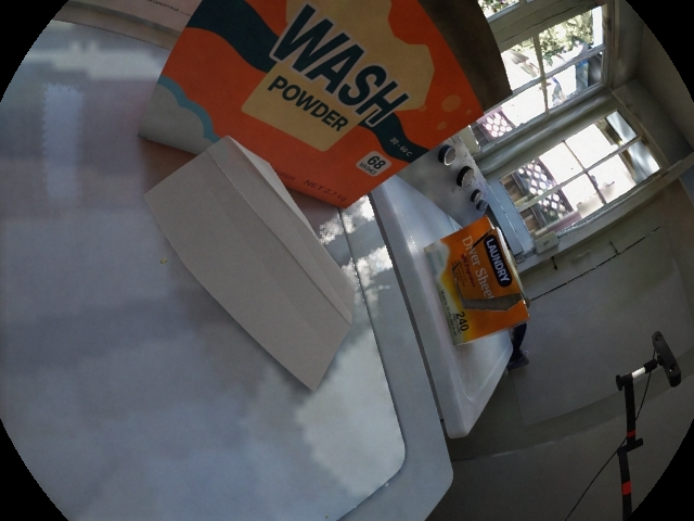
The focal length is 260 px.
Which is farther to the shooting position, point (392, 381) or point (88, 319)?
point (392, 381)

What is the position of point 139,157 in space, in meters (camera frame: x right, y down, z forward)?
(-0.136, -0.067, 0.125)

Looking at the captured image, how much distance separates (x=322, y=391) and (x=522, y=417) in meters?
1.226

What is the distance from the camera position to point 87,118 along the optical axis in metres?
0.096

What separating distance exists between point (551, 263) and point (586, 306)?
251 millimetres

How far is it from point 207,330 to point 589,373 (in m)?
1.305

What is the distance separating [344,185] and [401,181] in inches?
13.37

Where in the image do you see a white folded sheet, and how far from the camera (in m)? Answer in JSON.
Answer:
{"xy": [231, 199], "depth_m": 0.155}

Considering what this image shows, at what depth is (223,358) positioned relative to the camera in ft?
0.406

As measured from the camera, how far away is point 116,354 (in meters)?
0.081

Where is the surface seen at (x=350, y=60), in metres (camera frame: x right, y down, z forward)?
(0.002, -0.124, 0.130)

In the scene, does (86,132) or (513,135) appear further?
(513,135)

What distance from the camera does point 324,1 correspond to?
0.090 metres

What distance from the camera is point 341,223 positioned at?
27.5cm

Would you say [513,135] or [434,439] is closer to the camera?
[434,439]

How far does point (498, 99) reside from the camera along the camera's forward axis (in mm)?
175

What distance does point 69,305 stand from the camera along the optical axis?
70 mm

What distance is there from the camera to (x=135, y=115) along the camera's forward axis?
0.422 feet
